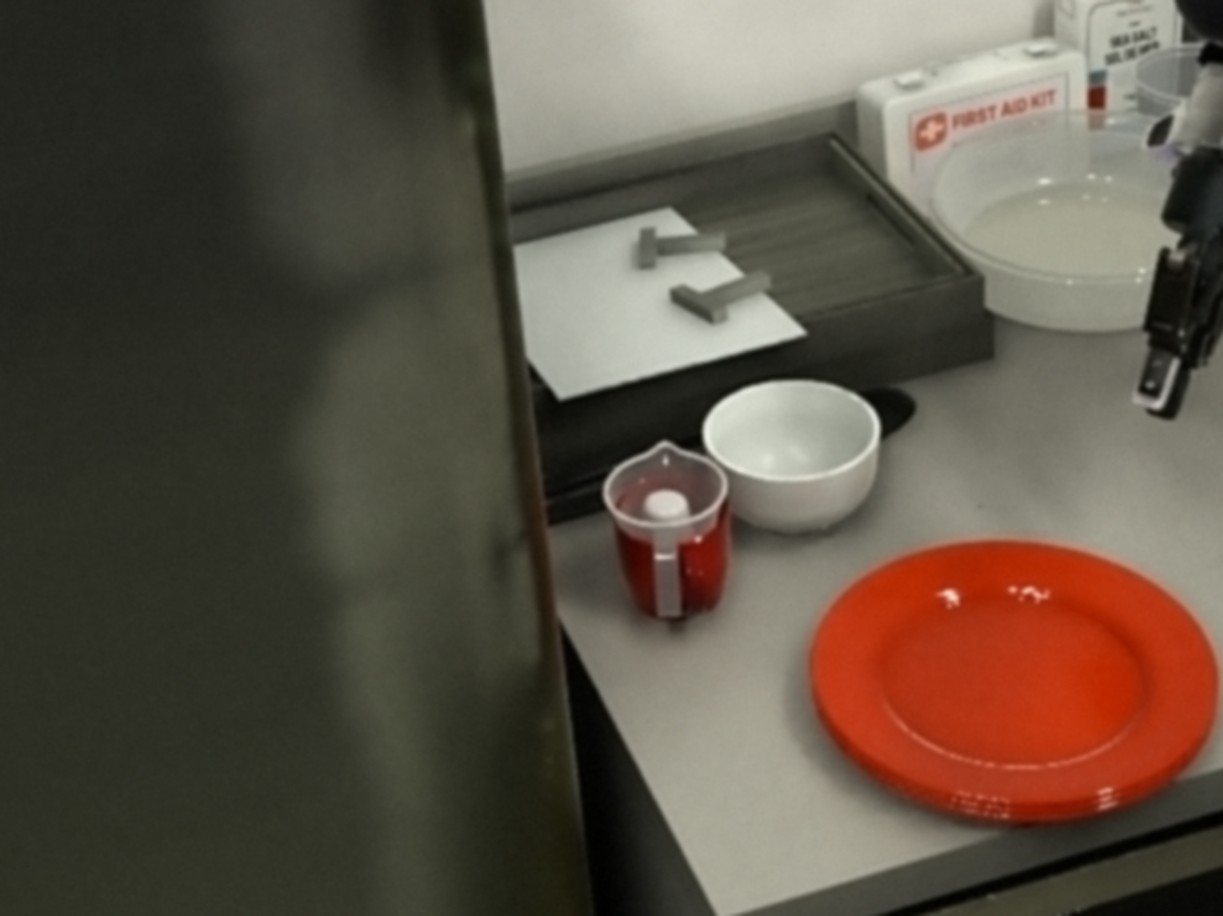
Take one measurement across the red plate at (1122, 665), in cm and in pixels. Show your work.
Real size ≈ 25.9 cm
Edge pixels: (810, 673), (1217, 673)
Size in pixels = 1217 - 810 = 407 px
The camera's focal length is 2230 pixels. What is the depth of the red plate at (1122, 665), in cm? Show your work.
Distance = focal length × real size / size in pixels = 2230 × 25.9 / 407 = 141.9 cm
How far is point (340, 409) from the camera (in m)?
1.158
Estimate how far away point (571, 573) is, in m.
1.653
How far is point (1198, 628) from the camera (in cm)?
147.6
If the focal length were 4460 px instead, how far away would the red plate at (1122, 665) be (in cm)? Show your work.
Distance = focal length × real size / size in pixels = 4460 × 25.9 / 407 = 283.8 cm
